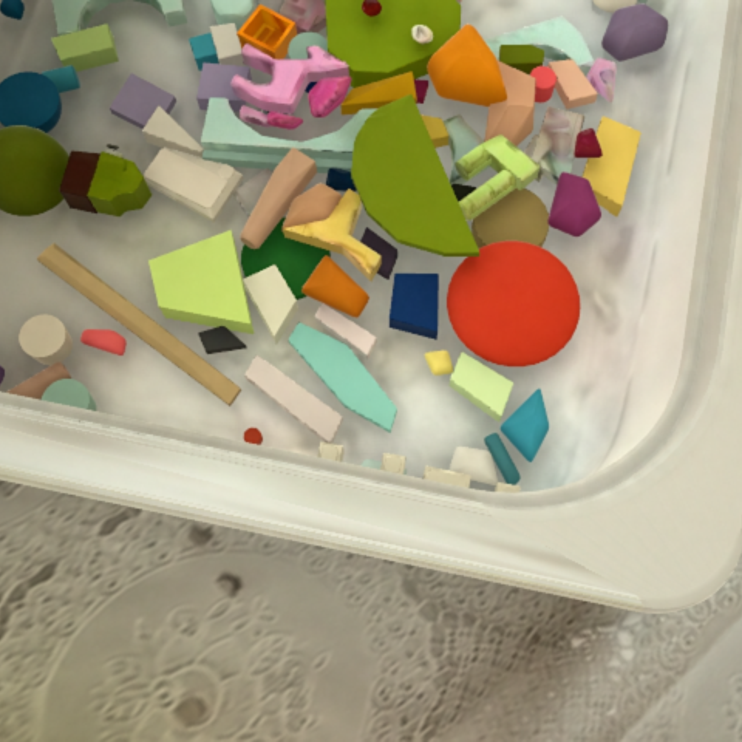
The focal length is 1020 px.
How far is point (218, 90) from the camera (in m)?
0.381
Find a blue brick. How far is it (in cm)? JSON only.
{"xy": [413, 302], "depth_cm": 35.8}
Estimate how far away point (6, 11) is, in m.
0.394
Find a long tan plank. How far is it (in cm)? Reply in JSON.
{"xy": [101, 297], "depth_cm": 35.9}
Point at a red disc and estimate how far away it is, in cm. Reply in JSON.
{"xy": [500, 286], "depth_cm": 35.4}
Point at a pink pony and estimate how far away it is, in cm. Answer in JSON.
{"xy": [289, 82], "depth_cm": 37.5}
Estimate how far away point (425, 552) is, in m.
0.256
